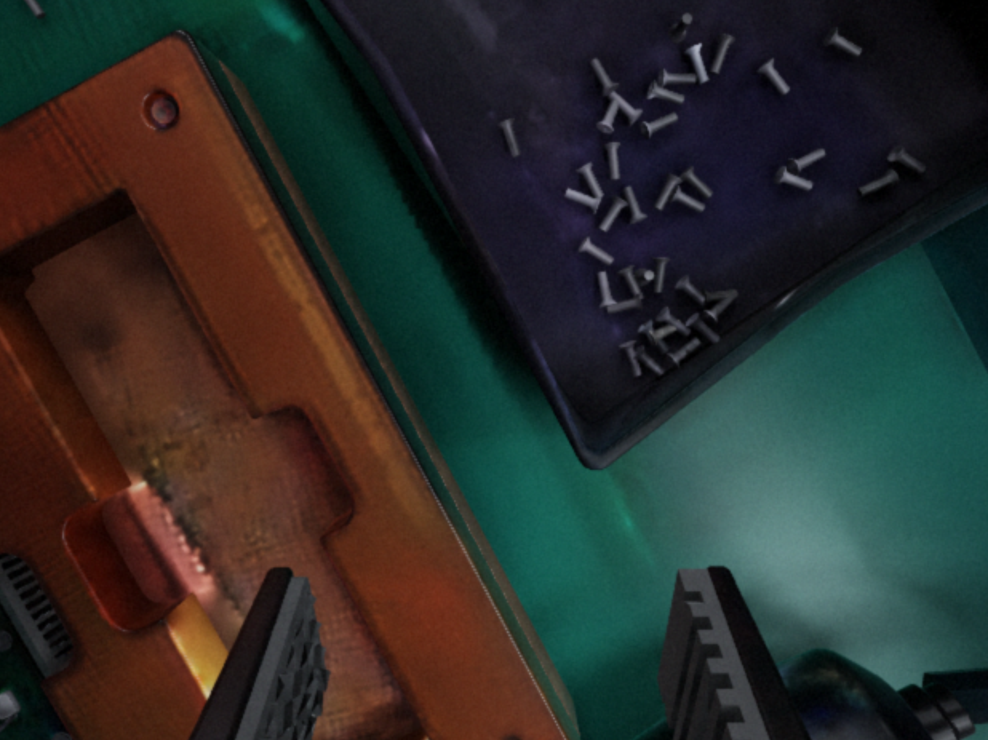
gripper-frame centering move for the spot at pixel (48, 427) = 4.6 in left / 0.7 in down
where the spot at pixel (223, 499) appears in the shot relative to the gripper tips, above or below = above
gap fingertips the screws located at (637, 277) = 5.1 in
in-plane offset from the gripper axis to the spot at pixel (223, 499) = 3.1 in left / 1.9 in down
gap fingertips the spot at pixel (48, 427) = 5.5 in
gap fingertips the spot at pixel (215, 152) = 5.4 in
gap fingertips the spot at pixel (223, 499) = 4.9 in
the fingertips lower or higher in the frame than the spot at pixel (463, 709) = higher
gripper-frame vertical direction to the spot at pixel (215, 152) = up
